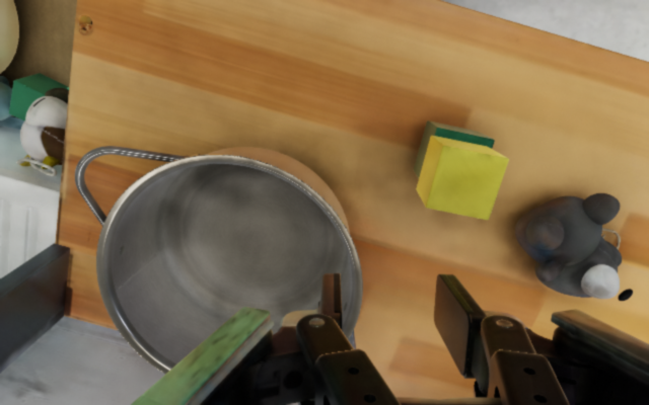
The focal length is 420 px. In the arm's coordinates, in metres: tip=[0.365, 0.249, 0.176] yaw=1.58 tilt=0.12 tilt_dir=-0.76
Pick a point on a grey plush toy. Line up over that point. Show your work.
Grey plush toy: at (566, 243)
Where the gripper would land: (374, 217)
Gap right in the picture ≈ 0.098 m
Gap up in the picture ≈ 0.000 m
Picture right, in the arm's axes = (cos(yaw), sin(yaw)) = (cos(1.58), sin(1.58)) = (-0.009, 1.000)
Picture up, in the arm's axes = (-sin(yaw), cos(yaw)) = (-1.000, -0.009)
Move = gap right × picture right + gap up × picture up = 0.098 × (-0.009, 1.000) + 0.000 × (-1.000, -0.009) = (-0.001, 0.098) m
Target = tip + move = (0.365, 0.249) + (-0.001, 0.098) = (0.364, 0.347) m
Length of the move = √((-0.001)² + 0.098²) = 0.098 m
Lined up to begin with (within 0.02 m)? 0.098 ≥ 0.02, so no
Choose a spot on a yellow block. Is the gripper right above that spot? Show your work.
Yellow block: at (464, 188)
Where the gripper would land: (374, 217)
Gap right in the picture ≈ 0.033 m
Gap up in the picture ≈ 0.037 m
Picture right, in the arm's axes = (cos(yaw), sin(yaw)) = (cos(1.58), sin(1.58)) = (-0.009, 1.000)
Picture up, in the arm's axes = (-sin(yaw), cos(yaw)) = (-1.000, -0.009)
Move = gap right × picture right + gap up × picture up = 0.033 × (-0.009, 1.000) + 0.037 × (-1.000, -0.009) = (-0.037, 0.033) m
Target = tip + move = (0.365, 0.249) + (-0.037, 0.033) = (0.328, 0.282) m
Length of the move = √((-0.037)² + 0.033²) = 0.050 m
Lined up (within 0.02 m)? 0.050 ≥ 0.02, so no
